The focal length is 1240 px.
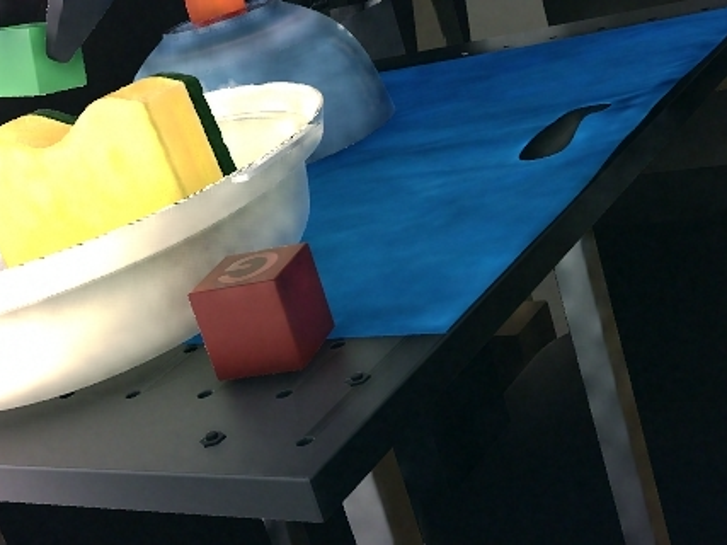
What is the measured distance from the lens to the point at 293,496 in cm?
30.6

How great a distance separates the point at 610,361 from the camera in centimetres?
69.3

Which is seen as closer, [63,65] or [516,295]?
[516,295]

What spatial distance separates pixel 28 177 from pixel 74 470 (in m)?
0.138

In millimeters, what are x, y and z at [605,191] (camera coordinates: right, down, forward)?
(89, -30, 457)

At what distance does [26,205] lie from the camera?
45.2 cm

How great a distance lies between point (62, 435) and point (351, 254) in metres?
0.129

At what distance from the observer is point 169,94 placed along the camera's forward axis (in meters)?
0.411

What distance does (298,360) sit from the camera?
36.2 centimetres

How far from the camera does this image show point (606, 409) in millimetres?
707

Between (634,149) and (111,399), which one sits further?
(634,149)

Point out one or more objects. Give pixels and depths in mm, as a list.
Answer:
- red cube [293,319]: 361 mm
- blue cloth [426,244]: 438 mm
- green cube [34,74]: 529 mm

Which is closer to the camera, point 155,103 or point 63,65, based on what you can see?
point 155,103

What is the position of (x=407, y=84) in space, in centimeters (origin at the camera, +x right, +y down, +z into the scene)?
(2.6, -10.9, 71.7)

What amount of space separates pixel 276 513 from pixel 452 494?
88.8cm

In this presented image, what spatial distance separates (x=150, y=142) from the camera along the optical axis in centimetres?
40.7

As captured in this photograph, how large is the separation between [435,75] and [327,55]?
0.381 feet

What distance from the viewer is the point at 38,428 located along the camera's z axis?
384 mm
